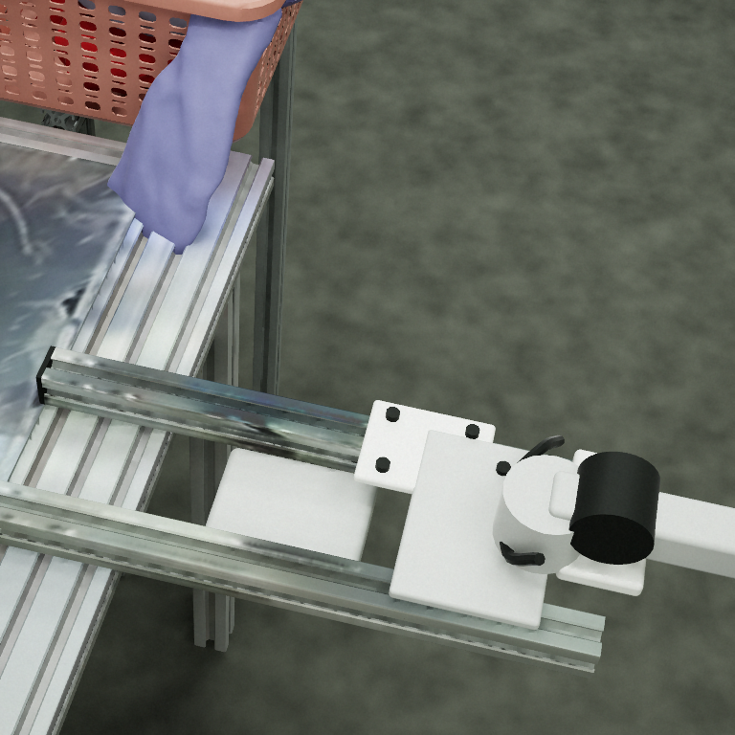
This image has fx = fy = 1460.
closer: pixel (389, 118) or pixel (228, 97) ... pixel (228, 97)
pixel (730, 318) distance from viewpoint (feet) ... 7.1
point-to-point distance the lilac shirt seen at (160, 170)–pixel (389, 118) (feet) ... 4.3
pixel (109, 679) / pixel (228, 97) distance (feet) ... 2.9
camera range to the lilac shirt seen at (160, 170) (feet) ... 3.7
measured distance pixel (184, 131) to pixel (429, 367) (feet) ... 3.3
distance from pixel (396, 357) to pixel (730, 318) (feet) ... 1.7
depth at pixel (396, 357) (feet) ... 6.8
